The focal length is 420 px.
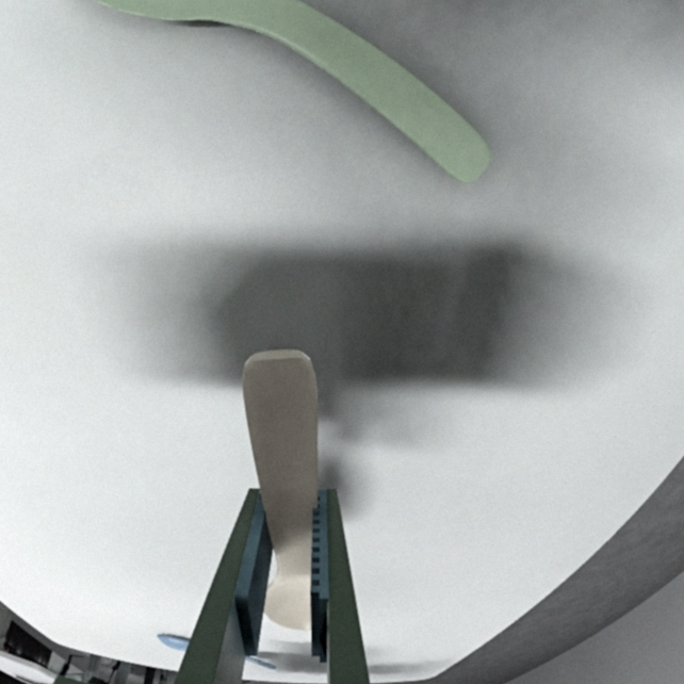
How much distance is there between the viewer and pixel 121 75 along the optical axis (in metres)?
0.10

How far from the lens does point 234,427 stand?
0.19 meters

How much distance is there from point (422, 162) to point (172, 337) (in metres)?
0.12

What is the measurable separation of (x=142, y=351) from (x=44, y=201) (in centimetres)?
7.6

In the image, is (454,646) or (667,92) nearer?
(667,92)

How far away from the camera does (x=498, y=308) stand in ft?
0.52

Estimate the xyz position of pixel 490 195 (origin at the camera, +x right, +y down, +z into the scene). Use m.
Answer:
(0.052, -0.052, 0.135)

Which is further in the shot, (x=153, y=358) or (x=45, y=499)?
(x=45, y=499)

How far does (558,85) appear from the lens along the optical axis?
0.367 feet

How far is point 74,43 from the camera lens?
9.5cm

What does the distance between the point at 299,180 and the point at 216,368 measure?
0.09 meters

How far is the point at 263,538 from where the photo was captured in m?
0.10

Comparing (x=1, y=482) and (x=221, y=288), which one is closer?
(x=221, y=288)

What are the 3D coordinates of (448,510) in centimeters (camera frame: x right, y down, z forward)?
(6.6, 10.1, 23.3)

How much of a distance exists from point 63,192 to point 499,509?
0.28 meters

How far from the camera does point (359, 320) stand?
161 mm

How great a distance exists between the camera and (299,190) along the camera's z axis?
13.3cm
